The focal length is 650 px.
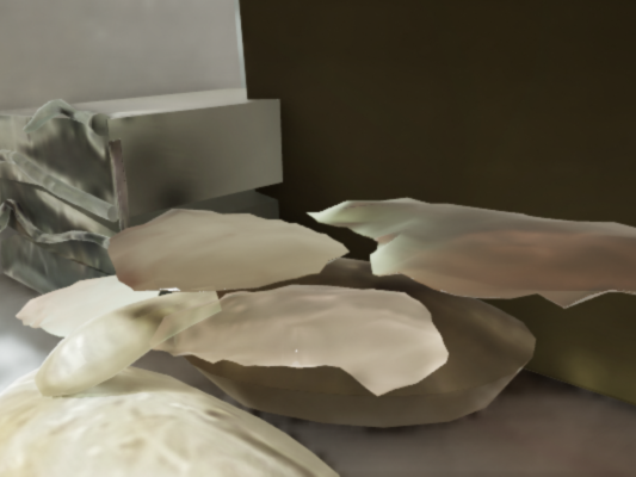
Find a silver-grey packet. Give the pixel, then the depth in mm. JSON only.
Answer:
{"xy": [74, 147], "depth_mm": 312}

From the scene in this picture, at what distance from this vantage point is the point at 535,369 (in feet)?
0.875

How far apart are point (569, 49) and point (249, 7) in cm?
18.0

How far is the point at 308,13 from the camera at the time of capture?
1.029ft

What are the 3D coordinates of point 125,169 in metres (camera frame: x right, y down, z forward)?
(-0.086, -0.031, 0.292)

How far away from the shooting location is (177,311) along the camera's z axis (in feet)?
0.628

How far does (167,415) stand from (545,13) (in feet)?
0.602

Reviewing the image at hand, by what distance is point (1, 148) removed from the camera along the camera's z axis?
0.388 metres

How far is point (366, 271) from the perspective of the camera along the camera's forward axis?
23.6cm

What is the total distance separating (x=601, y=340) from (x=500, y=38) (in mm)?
119

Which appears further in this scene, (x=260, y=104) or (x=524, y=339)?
(x=260, y=104)

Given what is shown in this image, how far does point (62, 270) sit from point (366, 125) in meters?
0.191

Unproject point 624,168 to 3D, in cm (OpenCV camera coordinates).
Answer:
(10.5, -2.4, 22.2)

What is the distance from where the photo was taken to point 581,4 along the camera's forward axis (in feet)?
0.720

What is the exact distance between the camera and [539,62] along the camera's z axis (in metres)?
0.235

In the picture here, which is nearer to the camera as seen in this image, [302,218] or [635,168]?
[635,168]

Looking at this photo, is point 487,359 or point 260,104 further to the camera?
point 260,104

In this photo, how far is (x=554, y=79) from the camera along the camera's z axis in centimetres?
23.2
